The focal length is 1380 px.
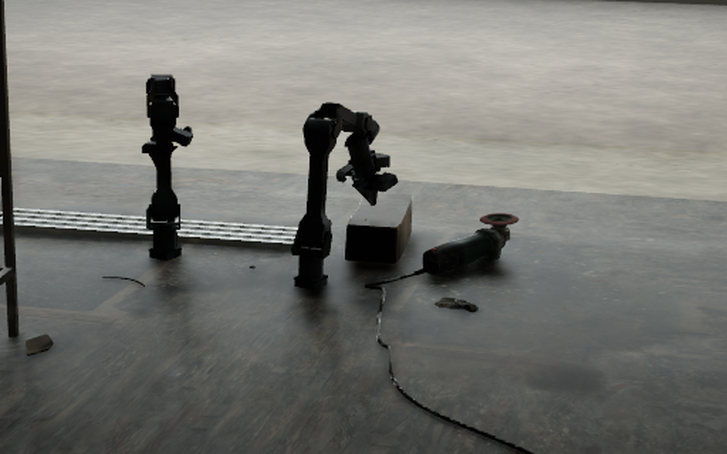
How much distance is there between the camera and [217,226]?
394.6 centimetres

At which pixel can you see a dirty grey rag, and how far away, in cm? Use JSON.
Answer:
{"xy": [449, 301], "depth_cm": 333.6}

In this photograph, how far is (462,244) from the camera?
3.61 m

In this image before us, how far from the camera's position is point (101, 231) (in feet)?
12.63

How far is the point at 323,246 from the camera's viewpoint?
3.40 metres

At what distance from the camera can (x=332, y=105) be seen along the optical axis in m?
3.45

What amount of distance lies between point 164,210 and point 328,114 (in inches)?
20.96

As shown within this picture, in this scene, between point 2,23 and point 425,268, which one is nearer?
point 2,23

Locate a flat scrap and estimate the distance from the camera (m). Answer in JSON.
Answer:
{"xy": [40, 346], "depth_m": 2.972}

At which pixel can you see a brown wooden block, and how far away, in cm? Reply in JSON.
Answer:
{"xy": [361, 241], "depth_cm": 366.8}

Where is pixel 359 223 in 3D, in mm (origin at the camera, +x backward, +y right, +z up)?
(-3679, -9, 9)

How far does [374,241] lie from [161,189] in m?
0.58

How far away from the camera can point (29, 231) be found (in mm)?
3892

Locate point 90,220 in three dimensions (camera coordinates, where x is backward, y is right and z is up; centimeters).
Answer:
(-396.1, -78.3, 1.8)

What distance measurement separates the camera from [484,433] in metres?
2.56

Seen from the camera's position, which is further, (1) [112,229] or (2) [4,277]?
(1) [112,229]

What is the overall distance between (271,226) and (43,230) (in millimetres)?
641

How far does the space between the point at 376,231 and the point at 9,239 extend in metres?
1.04

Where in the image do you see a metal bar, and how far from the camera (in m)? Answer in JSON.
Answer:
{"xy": [53, 230], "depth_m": 3.877}

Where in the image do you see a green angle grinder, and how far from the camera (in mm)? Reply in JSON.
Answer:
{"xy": [436, 263], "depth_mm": 3544}

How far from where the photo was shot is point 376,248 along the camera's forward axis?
3665 mm

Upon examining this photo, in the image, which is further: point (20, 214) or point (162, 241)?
point (20, 214)
